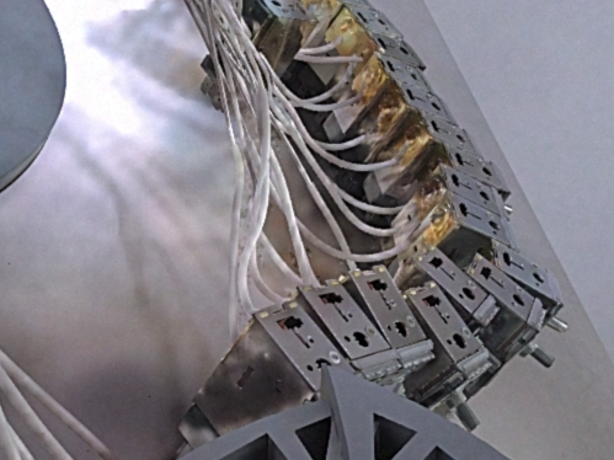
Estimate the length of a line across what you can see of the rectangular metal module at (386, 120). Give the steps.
Physical size ≈ 5.3 cm
Edges: (352, 135), (440, 97)
Apparent size = √((440 − 352)² + (135 − 97)²) = 96 px
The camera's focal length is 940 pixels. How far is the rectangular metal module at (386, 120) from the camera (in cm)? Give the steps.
Depth = focal length × physical size / apparent size = 940 × 5.3 / 96 = 51.9 cm
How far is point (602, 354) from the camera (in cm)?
56.8
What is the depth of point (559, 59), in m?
1.697
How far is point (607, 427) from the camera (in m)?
0.509
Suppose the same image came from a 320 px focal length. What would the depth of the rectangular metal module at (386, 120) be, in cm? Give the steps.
Depth = focal length × physical size / apparent size = 320 × 5.3 / 96 = 17.7 cm
